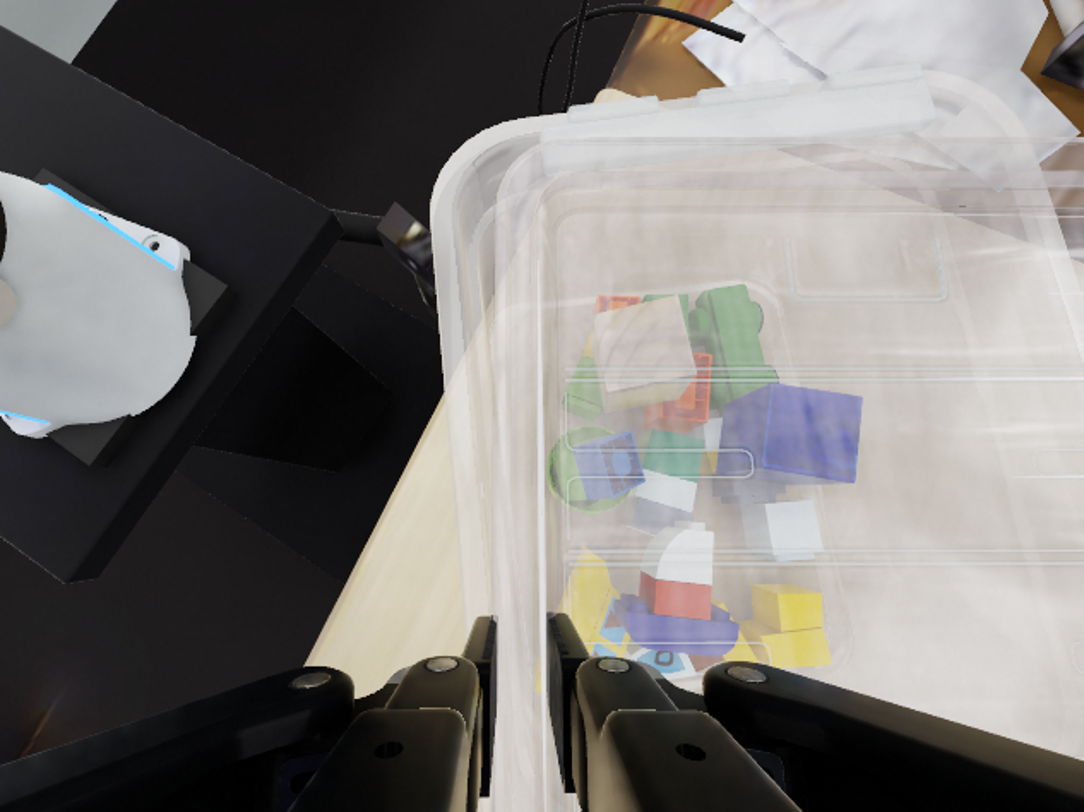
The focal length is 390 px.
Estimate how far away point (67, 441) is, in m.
0.29
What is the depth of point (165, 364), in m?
0.29
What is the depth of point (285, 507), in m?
1.02
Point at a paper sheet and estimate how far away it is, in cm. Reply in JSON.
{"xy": [973, 7], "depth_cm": 36.6}
